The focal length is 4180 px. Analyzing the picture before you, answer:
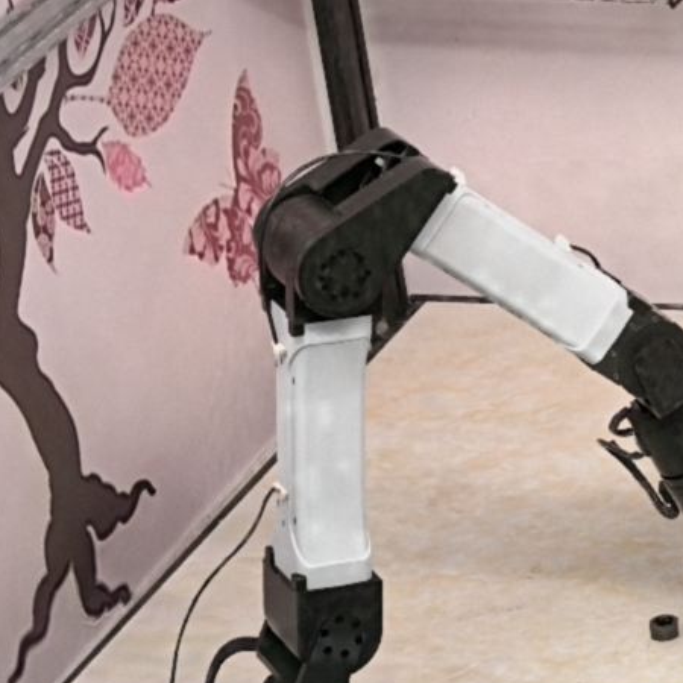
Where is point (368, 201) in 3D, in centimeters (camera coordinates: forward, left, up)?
(272.6, -1.7, 9.1)

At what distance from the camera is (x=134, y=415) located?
331.1cm

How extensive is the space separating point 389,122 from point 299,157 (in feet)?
0.334

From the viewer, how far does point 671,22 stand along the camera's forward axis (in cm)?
346.2

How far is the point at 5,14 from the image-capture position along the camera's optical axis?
310.7cm

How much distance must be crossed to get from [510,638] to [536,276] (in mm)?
346

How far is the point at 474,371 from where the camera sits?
3.471 m

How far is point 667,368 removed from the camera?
284.9 centimetres

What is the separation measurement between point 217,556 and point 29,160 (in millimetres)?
343

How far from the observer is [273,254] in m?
2.761

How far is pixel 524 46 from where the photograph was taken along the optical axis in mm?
3524

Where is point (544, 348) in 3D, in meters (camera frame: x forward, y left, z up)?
(3.490, -0.169, -0.006)

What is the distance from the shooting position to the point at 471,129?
3.579 metres

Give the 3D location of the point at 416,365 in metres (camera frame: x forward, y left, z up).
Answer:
(3.501, -0.063, -0.020)

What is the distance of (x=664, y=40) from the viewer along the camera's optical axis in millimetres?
3472

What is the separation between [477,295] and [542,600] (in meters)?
0.615

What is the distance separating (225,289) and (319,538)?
65.8 centimetres
